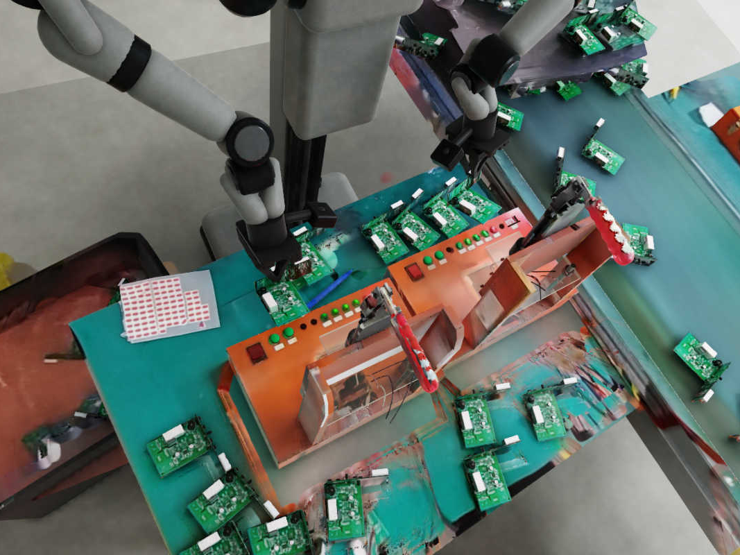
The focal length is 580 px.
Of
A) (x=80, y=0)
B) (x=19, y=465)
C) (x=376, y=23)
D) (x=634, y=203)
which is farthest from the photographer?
(x=19, y=465)

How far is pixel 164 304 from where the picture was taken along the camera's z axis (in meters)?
1.01

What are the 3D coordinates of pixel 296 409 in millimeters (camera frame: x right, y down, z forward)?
(-113, 203, 903)

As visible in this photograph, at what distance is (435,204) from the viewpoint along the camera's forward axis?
46.28 inches

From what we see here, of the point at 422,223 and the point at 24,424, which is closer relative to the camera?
the point at 422,223

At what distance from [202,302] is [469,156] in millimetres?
536

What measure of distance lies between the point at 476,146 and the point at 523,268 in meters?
0.26

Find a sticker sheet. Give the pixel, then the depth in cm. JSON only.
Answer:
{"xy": [161, 309], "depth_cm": 100.9}

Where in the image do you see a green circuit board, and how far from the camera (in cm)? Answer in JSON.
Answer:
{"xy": [286, 309], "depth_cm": 92.3}

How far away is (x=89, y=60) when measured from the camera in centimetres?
63.3

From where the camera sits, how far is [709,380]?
105.7 cm

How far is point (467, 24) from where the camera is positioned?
1243mm

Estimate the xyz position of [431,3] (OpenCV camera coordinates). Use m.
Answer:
(0.144, -0.642, 1.369)

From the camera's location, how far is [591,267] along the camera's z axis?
915 millimetres

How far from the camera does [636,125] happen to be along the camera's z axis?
1314 mm

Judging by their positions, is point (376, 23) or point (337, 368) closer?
point (337, 368)

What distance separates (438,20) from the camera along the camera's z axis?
1.35 m

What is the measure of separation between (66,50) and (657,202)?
111.4 centimetres

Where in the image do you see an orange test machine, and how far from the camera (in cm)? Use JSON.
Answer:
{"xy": [492, 290], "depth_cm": 84.9}

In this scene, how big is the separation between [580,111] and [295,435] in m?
0.94
